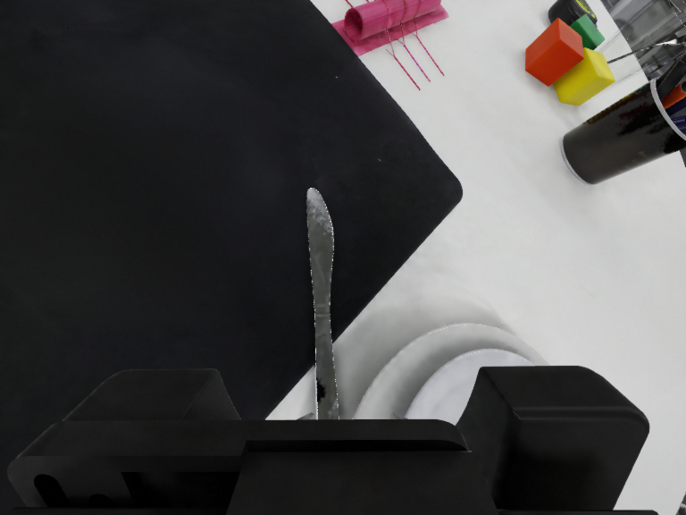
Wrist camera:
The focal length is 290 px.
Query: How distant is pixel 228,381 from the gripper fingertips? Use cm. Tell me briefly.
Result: I estimate 8.4 centimetres.
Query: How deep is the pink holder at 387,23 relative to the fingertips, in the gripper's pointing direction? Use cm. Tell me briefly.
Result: Roughly 26.7 centimetres ahead of the tips.
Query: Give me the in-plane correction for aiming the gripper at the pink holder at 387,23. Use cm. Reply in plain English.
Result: Needs 3.7 centimetres to the right and 25.5 centimetres up to point at the pink holder at 387,23.
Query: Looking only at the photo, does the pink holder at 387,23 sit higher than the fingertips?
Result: Yes.
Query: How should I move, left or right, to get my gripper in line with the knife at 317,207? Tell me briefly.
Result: It's left for the knife at 317,207.
